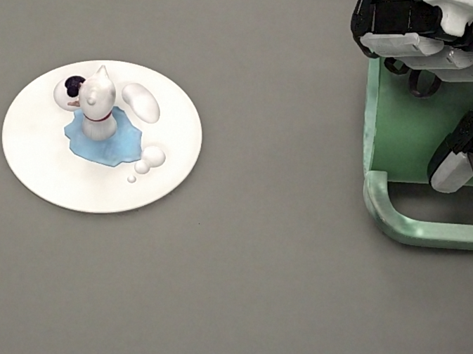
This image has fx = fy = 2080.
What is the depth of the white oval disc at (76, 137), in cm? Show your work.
Real size ≈ 10.7 cm
Edges: (2, 137), (201, 137)
Size in pixels = 201 - 2 = 199 px
Depth = focal length · real size / size in pixels = 2080 · 10.7 / 199 = 111.8 cm
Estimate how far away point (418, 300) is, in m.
1.05
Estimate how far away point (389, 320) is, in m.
1.04
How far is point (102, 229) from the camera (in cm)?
107.9
